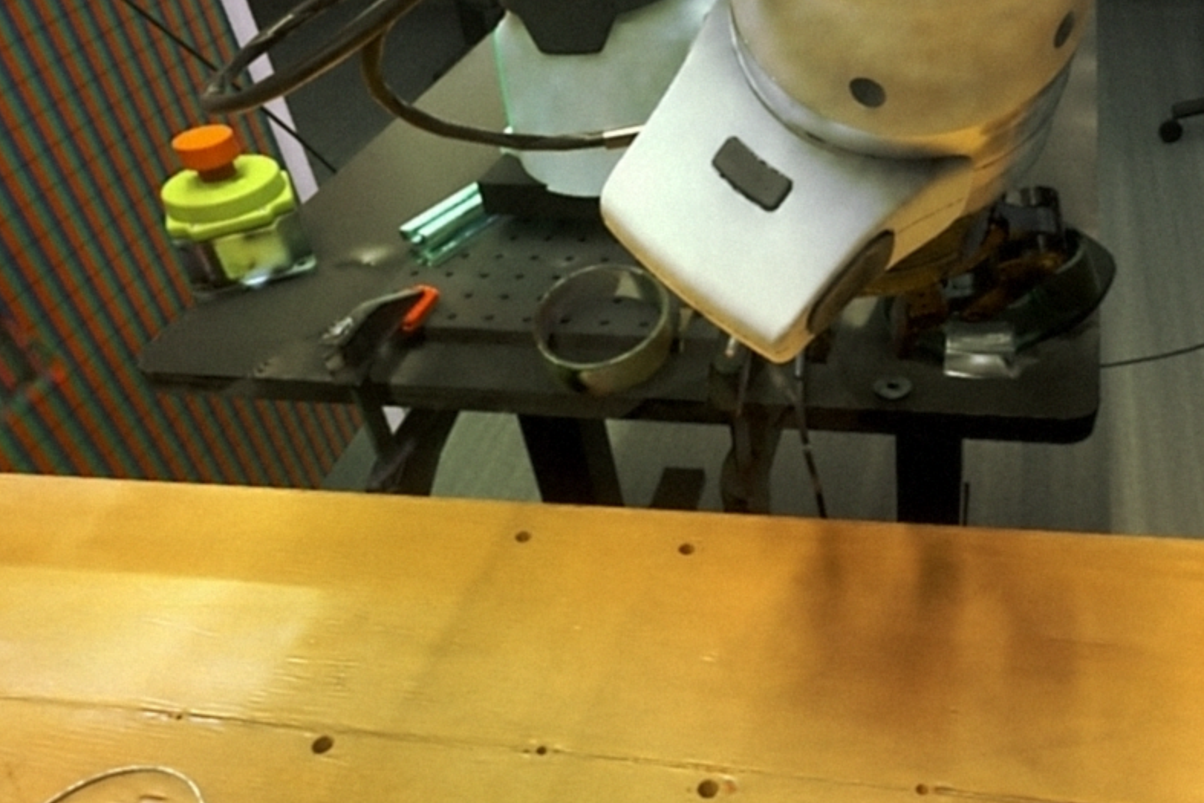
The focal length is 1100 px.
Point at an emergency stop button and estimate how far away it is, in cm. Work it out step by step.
Pixel: (210, 202)
Edge pixels: (211, 126), (254, 290)
Apparent span = sqrt((254 - 211)**2 + (290 - 126)**2) = 170 px
Real span ~ 11.1 cm
Distance from the camera = focal length * real span / apparent span = 1100 * 11.1 / 170 = 71.8 cm
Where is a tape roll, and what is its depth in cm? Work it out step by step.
Pixel: (568, 292)
Edge pixels: (536, 342), (670, 315)
Apparent span = sqrt((670 - 536)**2 + (342 - 315)**2) = 137 px
Real span ~ 7.9 cm
Distance from the camera = focal length * real span / apparent span = 1100 * 7.9 / 137 = 63.4 cm
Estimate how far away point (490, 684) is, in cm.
45.5
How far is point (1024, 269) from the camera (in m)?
0.395
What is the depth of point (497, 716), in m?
0.442
